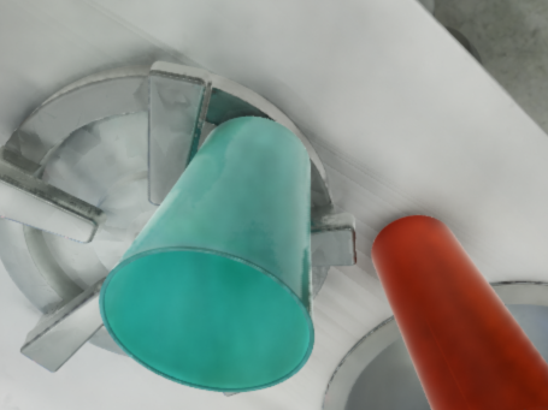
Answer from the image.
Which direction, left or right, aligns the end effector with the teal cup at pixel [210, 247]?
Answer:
Left
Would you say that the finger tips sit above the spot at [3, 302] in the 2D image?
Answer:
No
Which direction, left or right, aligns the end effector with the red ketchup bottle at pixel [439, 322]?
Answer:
Right
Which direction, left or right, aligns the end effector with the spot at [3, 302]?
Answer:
Left
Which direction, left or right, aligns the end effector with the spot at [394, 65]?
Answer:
Right
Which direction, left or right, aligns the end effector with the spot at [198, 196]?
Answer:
Left
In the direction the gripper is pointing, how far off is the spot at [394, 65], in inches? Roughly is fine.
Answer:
4 in
